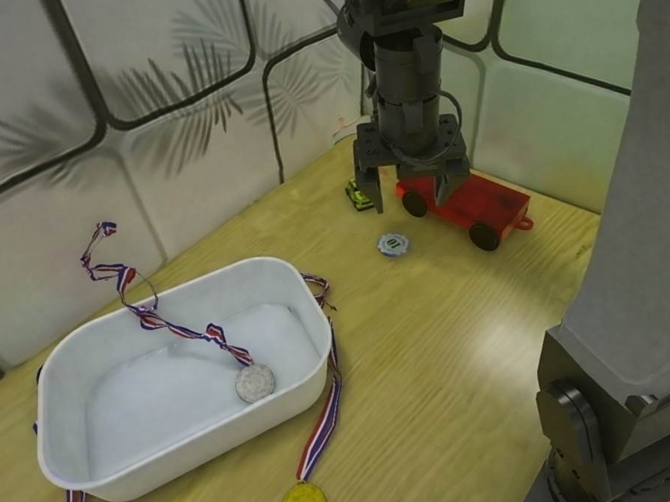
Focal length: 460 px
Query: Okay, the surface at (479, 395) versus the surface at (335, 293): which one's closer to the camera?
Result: surface at (479, 395)
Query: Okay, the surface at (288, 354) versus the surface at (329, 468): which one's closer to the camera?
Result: surface at (329, 468)
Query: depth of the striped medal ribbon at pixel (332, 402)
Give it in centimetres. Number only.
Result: 43.5
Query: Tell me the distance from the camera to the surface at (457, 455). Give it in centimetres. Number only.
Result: 39.7
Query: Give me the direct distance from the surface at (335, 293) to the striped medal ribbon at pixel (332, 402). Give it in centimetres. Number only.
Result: 13.2
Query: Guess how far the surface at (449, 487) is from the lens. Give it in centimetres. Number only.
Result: 38.1
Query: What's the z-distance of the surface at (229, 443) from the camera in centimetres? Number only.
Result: 40.5
